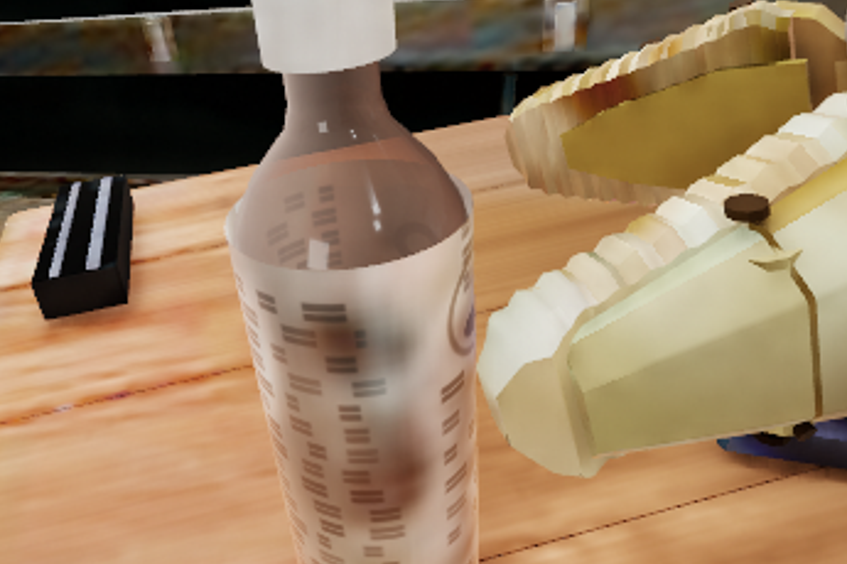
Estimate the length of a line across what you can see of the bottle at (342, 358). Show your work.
True size ~ 6.1 cm
Opposite edges: (253, 361), (476, 356)
Apparent size = sqrt((476 - 253)**2 + (361 - 356)**2) = 223 px
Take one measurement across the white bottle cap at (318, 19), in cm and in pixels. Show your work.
True size ~ 3.0 cm
Opposite edges: (255, 27), (392, 10)
Apparent size = sqrt((392 - 255)**2 + (27 - 10)**2) = 138 px
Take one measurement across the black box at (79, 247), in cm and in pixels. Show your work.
True size ~ 6.0 cm
Opposite edges: (42, 245), (132, 250)
Apparent size = sqrt((132 - 42)**2 + (250 - 245)**2) = 90 px
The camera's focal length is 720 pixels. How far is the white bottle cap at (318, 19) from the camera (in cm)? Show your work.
Distance from the camera = focal length * true size / apparent size = 720 * 3.0 / 138 = 15.7 cm
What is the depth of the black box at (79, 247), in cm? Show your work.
Distance from the camera = focal length * true size / apparent size = 720 * 6.0 / 90 = 48.0 cm
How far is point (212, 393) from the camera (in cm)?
38.4
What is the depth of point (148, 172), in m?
1.885
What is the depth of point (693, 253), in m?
0.113
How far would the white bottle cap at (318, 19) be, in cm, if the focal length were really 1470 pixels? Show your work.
Distance from the camera = focal length * true size / apparent size = 1470 * 3.0 / 138 = 32.0 cm
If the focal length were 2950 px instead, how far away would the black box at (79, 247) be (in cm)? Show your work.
Distance from the camera = focal length * true size / apparent size = 2950 * 6.0 / 90 = 196.7 cm
